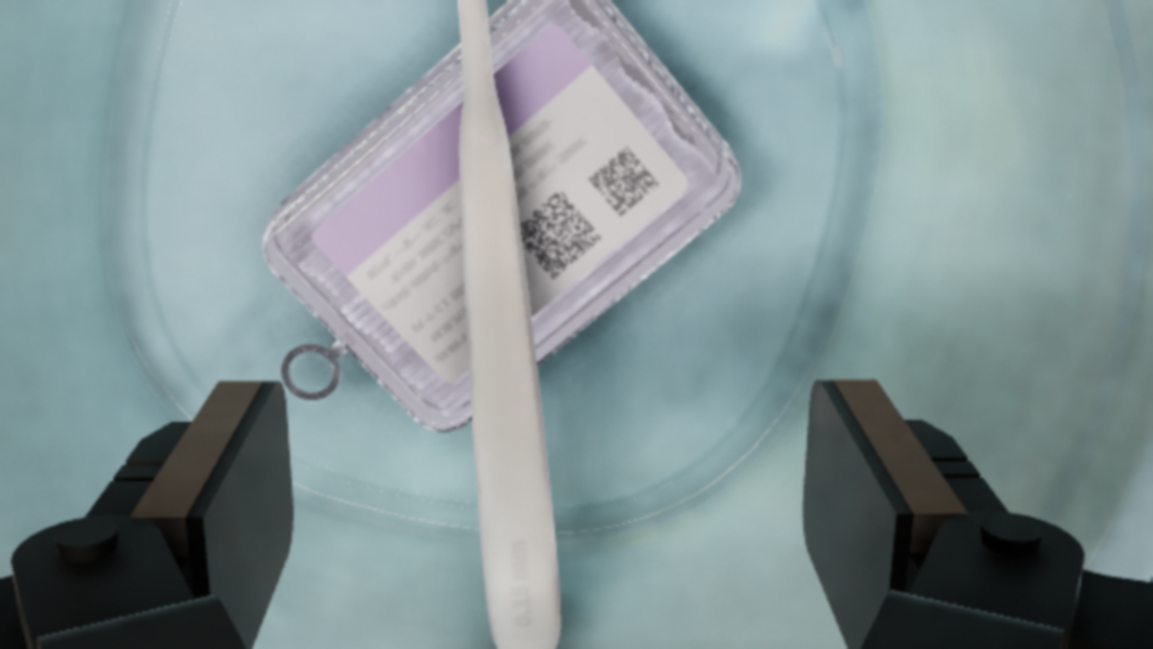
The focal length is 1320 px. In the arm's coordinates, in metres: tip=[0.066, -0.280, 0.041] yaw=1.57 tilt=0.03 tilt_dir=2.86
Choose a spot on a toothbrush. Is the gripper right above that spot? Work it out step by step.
Toothbrush: at (528, 608)
Going straight down, the gripper lands at: (540, 239)
Error right in the image ~ -0.003 m
Error up in the image ~ -0.075 m
Image right, in the arm's axes = (cos(yaw), sin(yaw)) = (cos(1.57), sin(1.57)) = (0.001, 1.000)
Image up, in the arm's axes = (-sin(yaw), cos(yaw)) = (-1.000, 0.001)
Move = error right * image right + error up * image up = -0.003 * (0.001, 1.000) + (-0.075) * (-1.000, 0.001) = (0.075, -0.003) m
Target = tip + move = (0.066, -0.280) + (0.075, -0.003) = (0.141, -0.283) m
Distance to move = sqrt(0.075**2 + (-0.003)**2) = 0.075 m
Lined up (within 0.02 m)? 0.075 >= 0.02, so no
